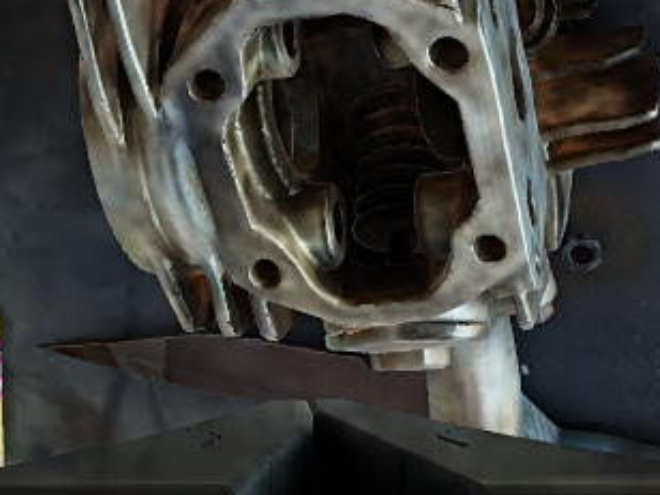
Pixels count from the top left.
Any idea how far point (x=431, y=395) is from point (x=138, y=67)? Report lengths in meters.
0.158 m.
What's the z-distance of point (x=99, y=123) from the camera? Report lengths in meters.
0.272 m.
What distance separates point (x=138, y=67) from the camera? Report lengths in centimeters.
26.5 cm.
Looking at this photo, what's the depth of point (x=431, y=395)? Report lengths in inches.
15.2 in.
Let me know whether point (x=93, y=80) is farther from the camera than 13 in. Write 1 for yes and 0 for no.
0
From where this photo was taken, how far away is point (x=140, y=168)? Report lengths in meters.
0.276 m.
